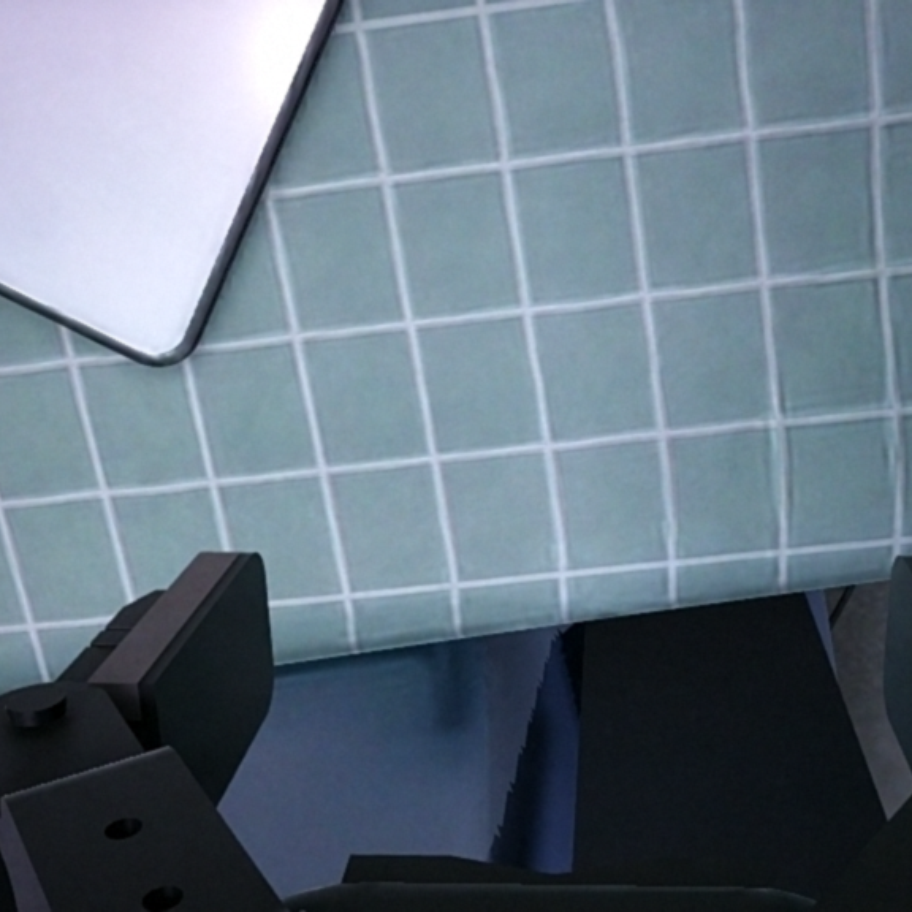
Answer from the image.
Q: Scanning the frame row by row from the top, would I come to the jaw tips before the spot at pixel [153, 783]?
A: yes
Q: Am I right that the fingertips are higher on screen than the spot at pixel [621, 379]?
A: no
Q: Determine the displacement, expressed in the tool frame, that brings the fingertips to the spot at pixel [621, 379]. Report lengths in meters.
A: right 0.008 m, then down 0.031 m, then forward 0.251 m
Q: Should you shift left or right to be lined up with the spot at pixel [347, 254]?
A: left
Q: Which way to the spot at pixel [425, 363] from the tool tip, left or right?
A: left
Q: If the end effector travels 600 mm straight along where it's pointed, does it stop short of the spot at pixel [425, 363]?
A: no
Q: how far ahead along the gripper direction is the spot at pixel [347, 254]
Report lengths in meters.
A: 0.251 m
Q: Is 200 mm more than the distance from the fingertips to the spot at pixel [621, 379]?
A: no
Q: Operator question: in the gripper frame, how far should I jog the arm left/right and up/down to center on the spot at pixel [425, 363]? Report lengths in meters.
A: left 0.057 m, then down 0.025 m
